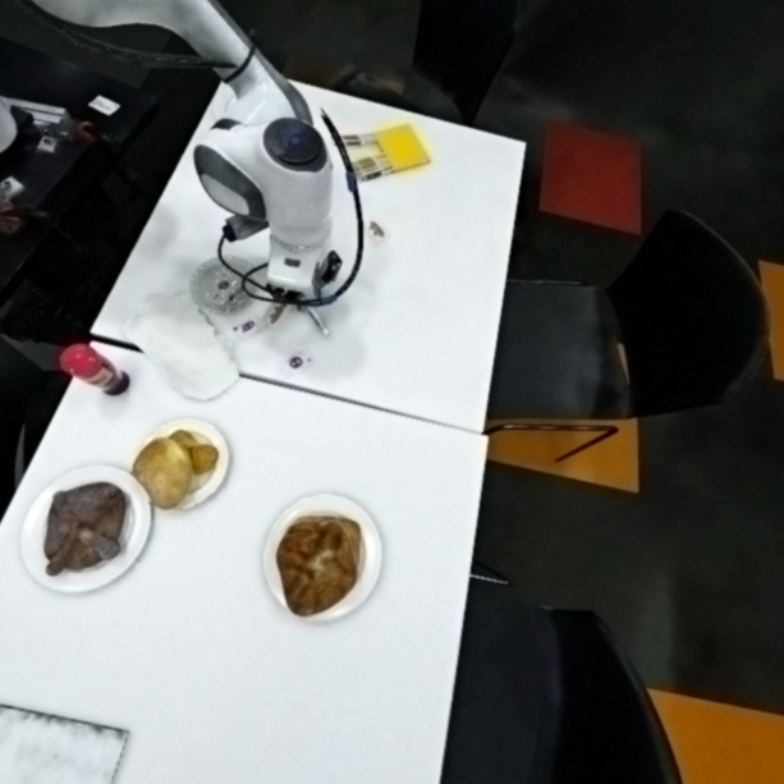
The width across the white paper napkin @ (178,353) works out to 128 millimeters.
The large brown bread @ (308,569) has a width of 108 millimeters.
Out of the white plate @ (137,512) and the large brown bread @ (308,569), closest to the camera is the large brown bread.
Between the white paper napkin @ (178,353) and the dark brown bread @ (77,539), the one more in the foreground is the dark brown bread.
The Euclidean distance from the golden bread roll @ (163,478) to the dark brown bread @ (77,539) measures 152 millimeters.
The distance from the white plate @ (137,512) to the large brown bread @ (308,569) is 305 millimeters.
